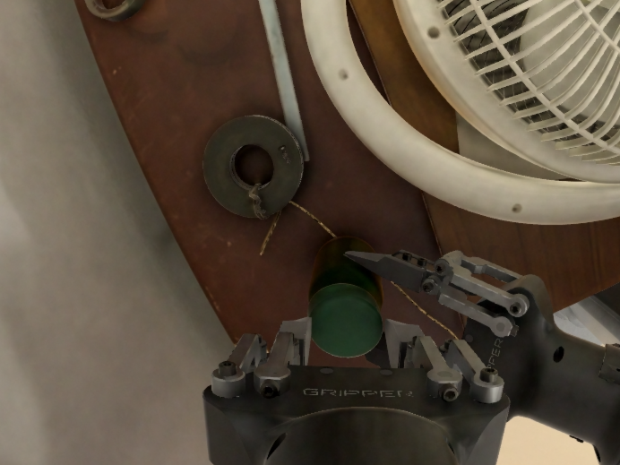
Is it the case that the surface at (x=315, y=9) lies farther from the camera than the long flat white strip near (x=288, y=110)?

No

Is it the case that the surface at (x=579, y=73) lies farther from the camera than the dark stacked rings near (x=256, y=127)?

No

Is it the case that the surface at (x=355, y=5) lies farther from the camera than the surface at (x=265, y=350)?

Yes

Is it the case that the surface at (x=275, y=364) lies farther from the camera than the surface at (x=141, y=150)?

No

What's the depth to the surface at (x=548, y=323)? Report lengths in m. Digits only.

0.18

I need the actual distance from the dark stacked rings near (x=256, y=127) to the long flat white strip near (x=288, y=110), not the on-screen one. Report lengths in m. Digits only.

0.03

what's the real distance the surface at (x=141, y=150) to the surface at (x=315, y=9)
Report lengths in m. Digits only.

0.17

